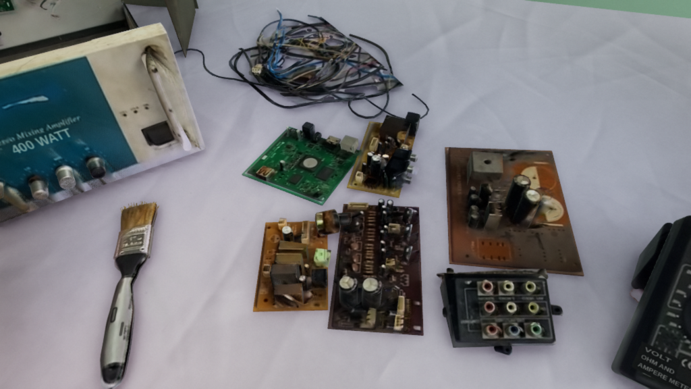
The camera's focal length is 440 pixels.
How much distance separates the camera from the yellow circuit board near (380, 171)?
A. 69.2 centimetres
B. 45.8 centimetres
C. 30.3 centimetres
B.
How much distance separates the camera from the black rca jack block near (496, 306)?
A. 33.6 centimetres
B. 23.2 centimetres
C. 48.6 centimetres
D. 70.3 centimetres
A.
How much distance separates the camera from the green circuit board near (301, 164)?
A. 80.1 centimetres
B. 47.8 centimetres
B.
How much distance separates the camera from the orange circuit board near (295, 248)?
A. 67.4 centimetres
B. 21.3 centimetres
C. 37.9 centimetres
C.
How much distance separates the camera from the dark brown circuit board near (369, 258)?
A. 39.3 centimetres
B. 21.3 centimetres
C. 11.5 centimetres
A.
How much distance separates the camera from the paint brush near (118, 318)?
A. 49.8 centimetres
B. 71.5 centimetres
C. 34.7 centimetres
C.
